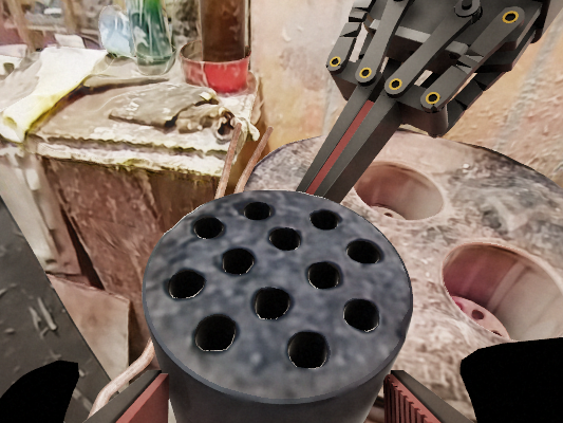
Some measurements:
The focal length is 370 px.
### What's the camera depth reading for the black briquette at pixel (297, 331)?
around 12.0 cm

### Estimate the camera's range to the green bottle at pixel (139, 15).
around 60.2 cm

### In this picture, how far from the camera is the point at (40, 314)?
around 54.1 cm

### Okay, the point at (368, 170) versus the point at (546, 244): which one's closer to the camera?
the point at (546, 244)

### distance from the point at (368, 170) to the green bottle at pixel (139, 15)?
around 45.2 cm

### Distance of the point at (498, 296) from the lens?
around 42.9 cm

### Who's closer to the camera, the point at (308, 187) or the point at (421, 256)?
the point at (308, 187)

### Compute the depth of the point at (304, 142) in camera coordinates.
around 47.3 cm

